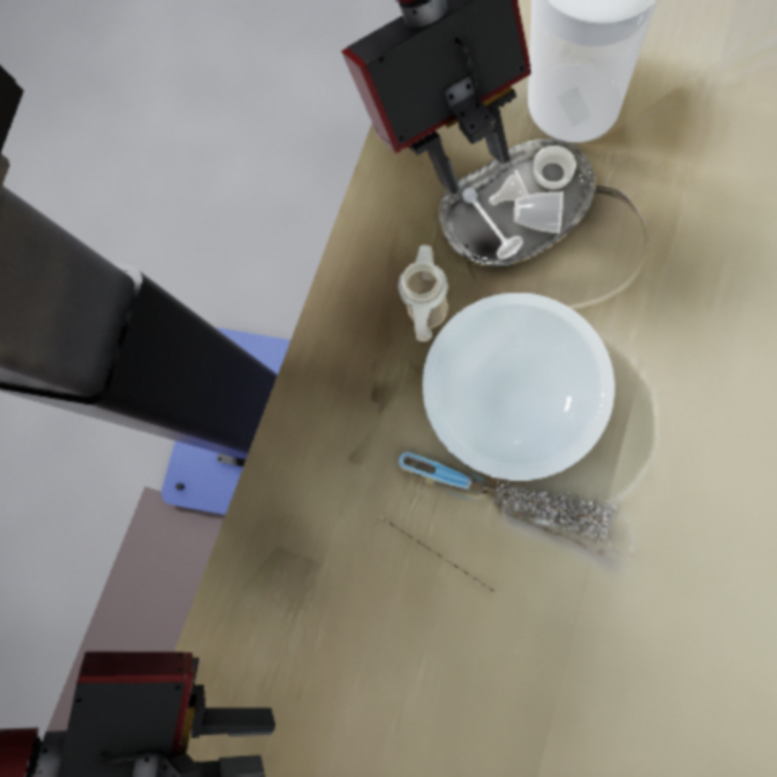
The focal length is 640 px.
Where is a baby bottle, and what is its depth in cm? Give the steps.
Location: (421, 305)
Edges: (403, 301), (446, 284)
Span in pixels = √((446 - 403)² + (301 - 284)²) = 46 px
Real span ≈ 4.9 cm
Distance = focal length · real span / span in pixels = 640 · 4.9 / 46 = 68.2 cm
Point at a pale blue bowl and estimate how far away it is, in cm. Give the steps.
Location: (502, 415)
Edges: (422, 386), (615, 386)
Span in pixels = 615 - 422 = 193 px
Real span ≈ 20.4 cm
Distance = focal length · real span / span in pixels = 640 · 20.4 / 193 = 67.6 cm
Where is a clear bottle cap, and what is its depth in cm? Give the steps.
Location: (531, 212)
Edges: (515, 212), (561, 212)
Span in pixels = 561 - 515 = 46 px
Real span ≈ 5.4 cm
Distance = focal length · real span / span in pixels = 640 · 5.4 / 46 = 75.1 cm
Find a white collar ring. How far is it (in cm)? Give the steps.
Location: (565, 162)
Edges: (534, 167), (576, 167)
Span in pixels = 576 - 534 = 42 px
Real span ≈ 5.1 cm
Distance = focal length · real span / span in pixels = 640 · 5.1 / 42 = 77.7 cm
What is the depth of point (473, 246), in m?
0.771
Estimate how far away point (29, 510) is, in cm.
146.1
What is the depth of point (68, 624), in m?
1.408
